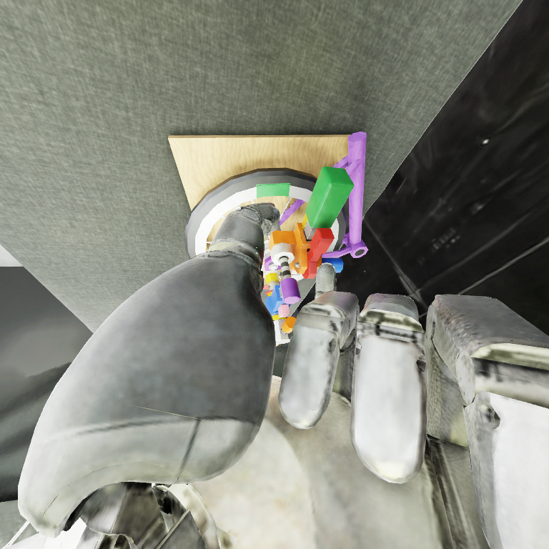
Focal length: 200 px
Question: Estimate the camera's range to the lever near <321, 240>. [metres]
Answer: 0.163 metres

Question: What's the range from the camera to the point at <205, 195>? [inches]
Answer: 10.2 inches

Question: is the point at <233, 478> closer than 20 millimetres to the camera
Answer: no

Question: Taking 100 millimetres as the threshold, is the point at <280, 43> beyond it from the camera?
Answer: yes

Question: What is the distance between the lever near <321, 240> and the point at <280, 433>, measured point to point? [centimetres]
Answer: 13.2 centimetres

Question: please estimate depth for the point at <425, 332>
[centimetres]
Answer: 7.1 centimetres

